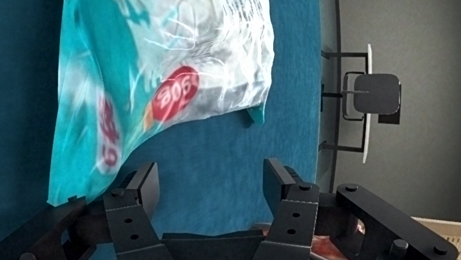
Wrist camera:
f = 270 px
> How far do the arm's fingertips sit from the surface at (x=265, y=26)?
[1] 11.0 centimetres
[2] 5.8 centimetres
1
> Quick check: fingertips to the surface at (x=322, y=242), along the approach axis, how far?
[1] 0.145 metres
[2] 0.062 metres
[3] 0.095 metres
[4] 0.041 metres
2
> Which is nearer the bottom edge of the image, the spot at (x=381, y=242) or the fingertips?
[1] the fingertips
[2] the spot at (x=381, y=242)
2
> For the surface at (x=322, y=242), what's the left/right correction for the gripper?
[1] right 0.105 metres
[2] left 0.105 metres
1
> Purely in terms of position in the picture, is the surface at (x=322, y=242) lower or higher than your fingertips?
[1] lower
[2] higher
1
